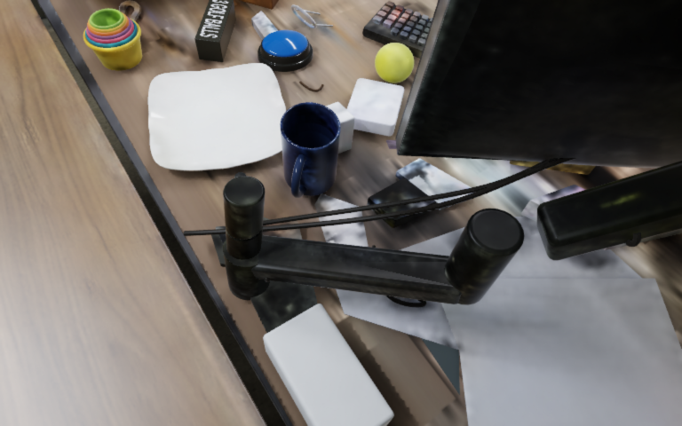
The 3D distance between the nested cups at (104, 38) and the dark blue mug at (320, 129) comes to 37.5 centimetres.
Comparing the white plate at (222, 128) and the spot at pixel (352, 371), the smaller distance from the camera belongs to the spot at pixel (352, 371).
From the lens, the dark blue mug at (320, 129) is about 64.2 centimetres away.
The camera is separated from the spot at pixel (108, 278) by 51.1 centimetres.
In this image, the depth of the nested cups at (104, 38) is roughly 71.6 centimetres.
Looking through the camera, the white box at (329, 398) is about 46.0 centimetres away.
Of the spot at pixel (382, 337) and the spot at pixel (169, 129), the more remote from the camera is the spot at pixel (169, 129).
